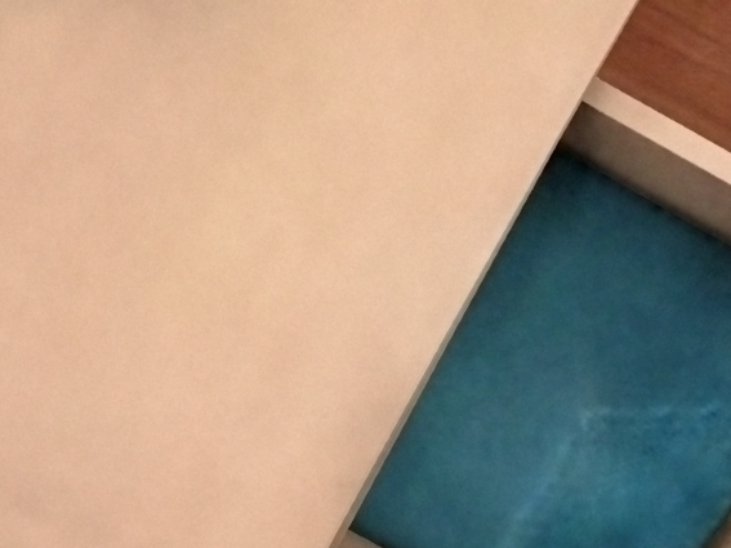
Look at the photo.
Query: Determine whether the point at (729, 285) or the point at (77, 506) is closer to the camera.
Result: The point at (77, 506).
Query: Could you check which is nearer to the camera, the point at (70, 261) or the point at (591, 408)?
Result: The point at (70, 261).
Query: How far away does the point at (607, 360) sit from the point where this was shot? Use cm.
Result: 22.9 cm.
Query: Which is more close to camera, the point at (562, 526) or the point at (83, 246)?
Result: The point at (83, 246).
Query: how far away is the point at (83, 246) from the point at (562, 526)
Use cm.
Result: 12.5 cm.
